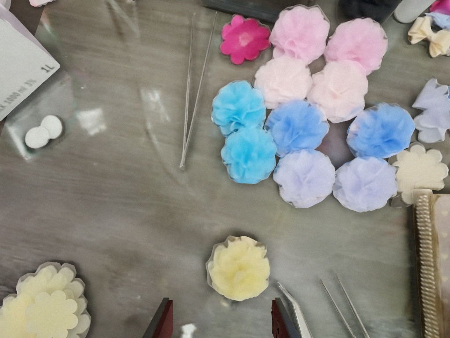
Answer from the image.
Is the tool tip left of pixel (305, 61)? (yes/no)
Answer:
yes
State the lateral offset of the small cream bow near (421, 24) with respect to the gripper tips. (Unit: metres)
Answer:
right 0.185 metres
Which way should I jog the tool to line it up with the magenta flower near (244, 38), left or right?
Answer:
right
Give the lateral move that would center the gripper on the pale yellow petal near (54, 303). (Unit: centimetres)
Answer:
left 13.3 centimetres
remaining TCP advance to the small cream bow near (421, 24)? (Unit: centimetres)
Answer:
approximately 5.1 centimetres
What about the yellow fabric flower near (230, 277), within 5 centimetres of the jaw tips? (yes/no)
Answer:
yes
